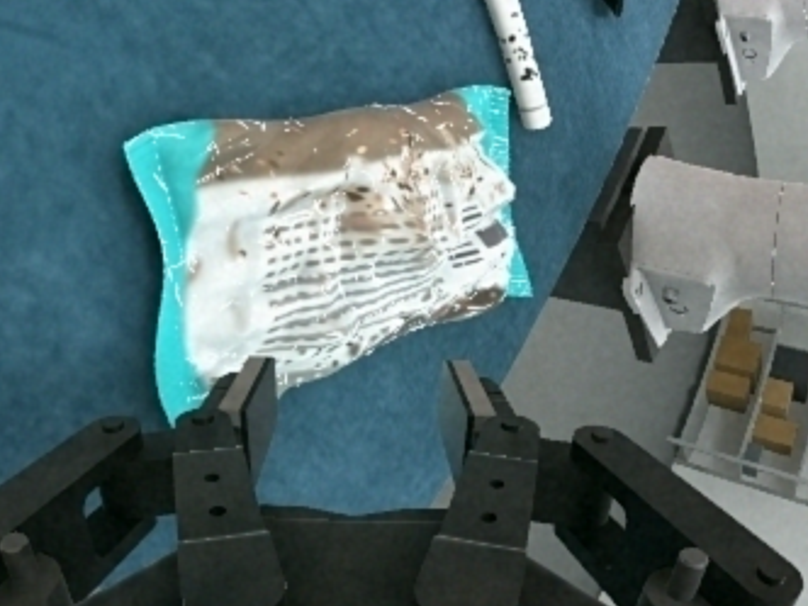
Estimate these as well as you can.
**State the lateral offset of pixel (64, 174) with respect to the gripper tips. Report lengths in centimeters. Answer in JSON. Positive means right.**
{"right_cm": -11.2}

**Distance from the jaw tips to pixel (64, 174) along the approach axis? Report lengths in centimeters. Answer in JSON.**
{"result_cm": 5.4}

**Find the gripper-frame vertical offset from the pointing axis to pixel (64, 174). Report lengths in centimeters. Answer in JSON. Count up as positive.**
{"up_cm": 6.3}

